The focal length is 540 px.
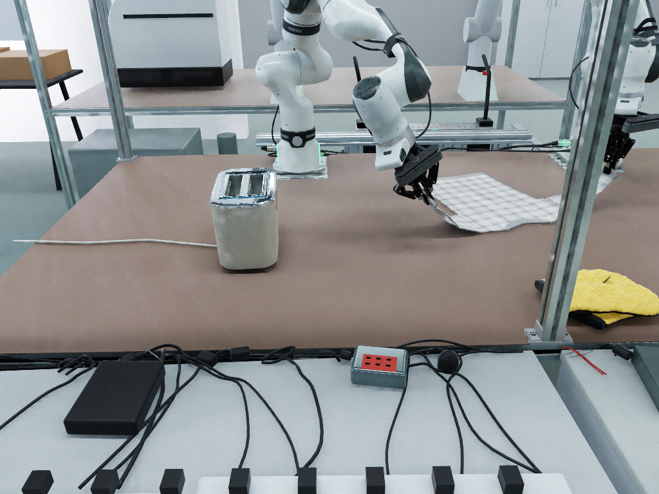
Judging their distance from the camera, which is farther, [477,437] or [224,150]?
[224,150]

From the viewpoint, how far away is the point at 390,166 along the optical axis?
1238mm

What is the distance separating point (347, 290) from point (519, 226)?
0.58 meters

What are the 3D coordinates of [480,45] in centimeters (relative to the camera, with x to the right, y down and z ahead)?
(79.0, -105.6, 284.0)

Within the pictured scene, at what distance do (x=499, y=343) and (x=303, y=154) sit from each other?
1030 millimetres

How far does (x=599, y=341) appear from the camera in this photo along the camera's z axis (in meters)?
1.04

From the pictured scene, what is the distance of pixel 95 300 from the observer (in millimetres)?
1195

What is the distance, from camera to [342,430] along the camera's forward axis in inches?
33.93

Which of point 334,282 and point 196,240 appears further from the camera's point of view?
point 196,240

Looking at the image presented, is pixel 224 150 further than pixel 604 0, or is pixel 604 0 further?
pixel 224 150

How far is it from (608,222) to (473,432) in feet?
3.07

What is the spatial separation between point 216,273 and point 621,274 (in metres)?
0.95

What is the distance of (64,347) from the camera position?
1.05 meters

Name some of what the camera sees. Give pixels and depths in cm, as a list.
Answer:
- checkered cloth (479, 200): 165.5 cm

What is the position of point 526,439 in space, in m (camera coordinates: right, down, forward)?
(0.306, 0.298, 0.841)

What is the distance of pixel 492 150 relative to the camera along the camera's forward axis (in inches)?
79.79

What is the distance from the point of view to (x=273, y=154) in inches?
79.92

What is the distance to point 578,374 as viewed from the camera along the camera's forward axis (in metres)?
0.97
